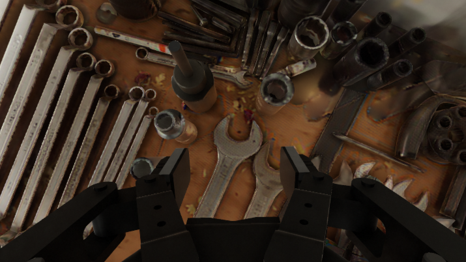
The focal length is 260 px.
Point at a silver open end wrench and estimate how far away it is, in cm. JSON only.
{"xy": [225, 164], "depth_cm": 27.5}
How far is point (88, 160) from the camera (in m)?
0.280
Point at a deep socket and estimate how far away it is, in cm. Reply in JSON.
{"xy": [276, 98], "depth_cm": 27.5}
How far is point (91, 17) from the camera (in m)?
0.294
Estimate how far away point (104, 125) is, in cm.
28.4
